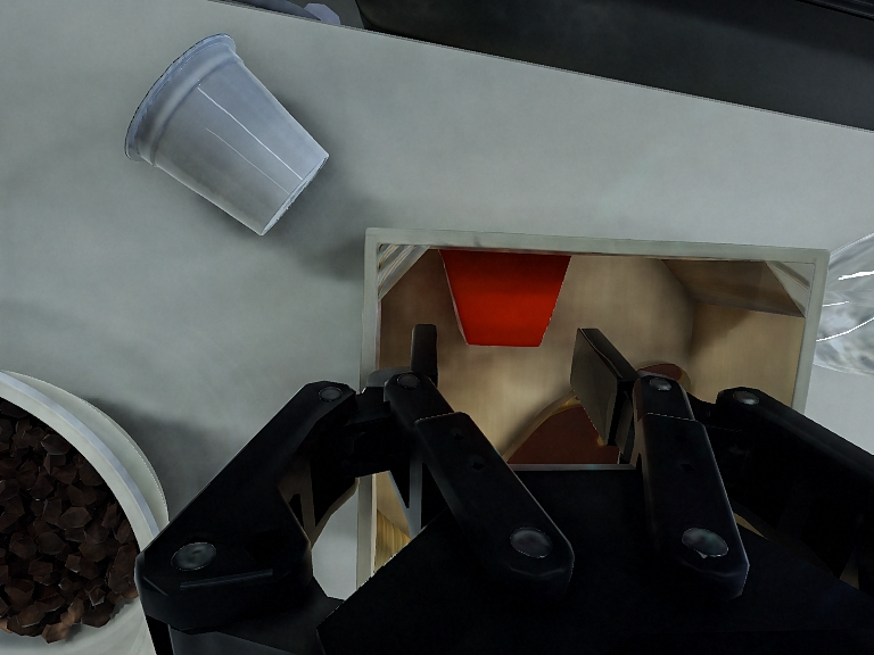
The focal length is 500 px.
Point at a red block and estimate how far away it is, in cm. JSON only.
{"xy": [489, 308], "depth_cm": 15.9}
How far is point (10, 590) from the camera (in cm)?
18.3
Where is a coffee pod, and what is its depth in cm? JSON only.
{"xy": [248, 127], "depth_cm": 15.0}
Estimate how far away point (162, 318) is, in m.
0.196
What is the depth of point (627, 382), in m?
0.132
